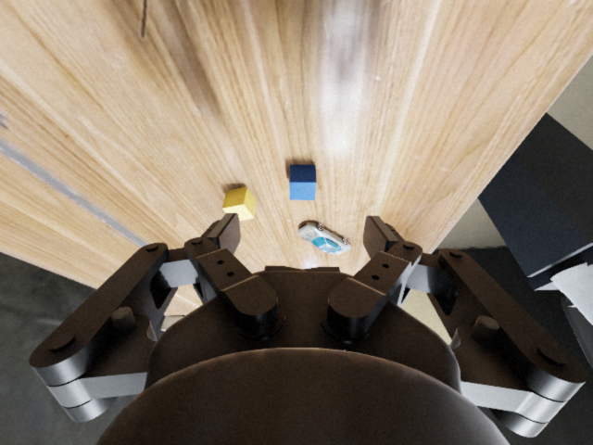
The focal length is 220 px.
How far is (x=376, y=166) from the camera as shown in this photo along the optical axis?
0.22 m

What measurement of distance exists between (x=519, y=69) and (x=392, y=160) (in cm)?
9.7

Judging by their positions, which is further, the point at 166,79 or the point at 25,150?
the point at 25,150

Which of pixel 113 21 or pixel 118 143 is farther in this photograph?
pixel 118 143

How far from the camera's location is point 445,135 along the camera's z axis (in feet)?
0.63

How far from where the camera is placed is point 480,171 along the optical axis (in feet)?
0.73

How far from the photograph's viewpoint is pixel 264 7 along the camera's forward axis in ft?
0.41

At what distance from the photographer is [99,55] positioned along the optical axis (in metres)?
0.15

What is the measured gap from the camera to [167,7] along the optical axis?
12.7 centimetres

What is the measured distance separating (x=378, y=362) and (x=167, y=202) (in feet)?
0.97

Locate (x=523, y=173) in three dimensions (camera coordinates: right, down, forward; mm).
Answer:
(457, -98, 442)

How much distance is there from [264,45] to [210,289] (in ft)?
0.49

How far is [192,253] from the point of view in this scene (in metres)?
0.10

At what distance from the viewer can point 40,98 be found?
169 millimetres

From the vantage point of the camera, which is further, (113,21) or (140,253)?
(113,21)

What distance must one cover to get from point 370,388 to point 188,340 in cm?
5.2

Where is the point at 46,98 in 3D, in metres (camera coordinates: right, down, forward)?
(-0.192, -0.095, 0.169)

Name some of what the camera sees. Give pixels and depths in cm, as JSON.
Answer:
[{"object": "blue block", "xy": [299, 187], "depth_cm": 20.9}, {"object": "grey toy car", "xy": [324, 235], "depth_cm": 30.1}, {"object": "yellow block", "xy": [244, 203], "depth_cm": 23.0}]
